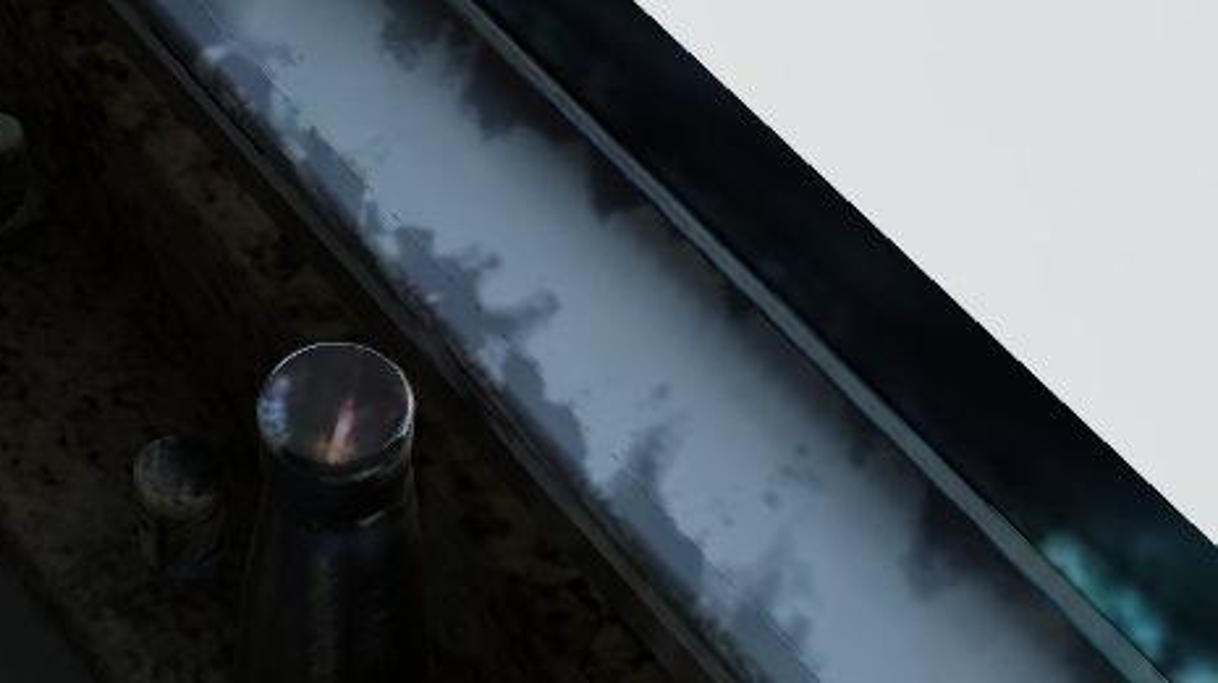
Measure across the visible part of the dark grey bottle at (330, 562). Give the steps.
Real span ≈ 5.8 cm
Opposite edges: (248, 562), (424, 562)
Apparent span = 424 - 248 = 176 px
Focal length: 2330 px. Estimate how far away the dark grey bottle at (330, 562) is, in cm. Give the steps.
Distance from the camera = focal length · real span / apparent span = 2330 · 5.8 / 176 = 76.8 cm
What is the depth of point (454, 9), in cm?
79.9
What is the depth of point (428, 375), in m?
0.813
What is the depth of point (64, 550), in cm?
90.7
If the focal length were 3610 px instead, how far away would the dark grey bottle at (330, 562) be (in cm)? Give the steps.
Distance from the camera = focal length · real span / apparent span = 3610 · 5.8 / 176 = 119.0 cm
